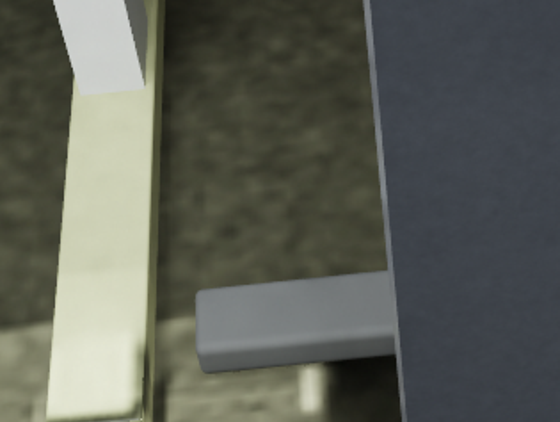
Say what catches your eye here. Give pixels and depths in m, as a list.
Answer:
- grey rectangular bar [226, 337]: 1.041 m

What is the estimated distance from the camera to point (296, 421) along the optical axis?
3.365 feet

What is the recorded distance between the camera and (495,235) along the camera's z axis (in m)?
0.522

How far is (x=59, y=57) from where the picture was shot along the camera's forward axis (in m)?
1.299

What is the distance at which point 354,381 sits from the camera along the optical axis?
1.042m

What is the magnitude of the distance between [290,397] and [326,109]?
10.79 inches

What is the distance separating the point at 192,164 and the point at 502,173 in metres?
0.711

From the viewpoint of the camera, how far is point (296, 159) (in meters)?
1.189

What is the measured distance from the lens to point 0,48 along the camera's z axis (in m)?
1.315

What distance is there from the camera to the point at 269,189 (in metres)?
1.171

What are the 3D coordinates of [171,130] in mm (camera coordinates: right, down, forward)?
(-84, -62, 1226)

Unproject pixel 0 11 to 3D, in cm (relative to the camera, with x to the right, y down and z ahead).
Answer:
(-23.6, -16.8, 134.8)

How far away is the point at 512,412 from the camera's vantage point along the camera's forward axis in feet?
1.952
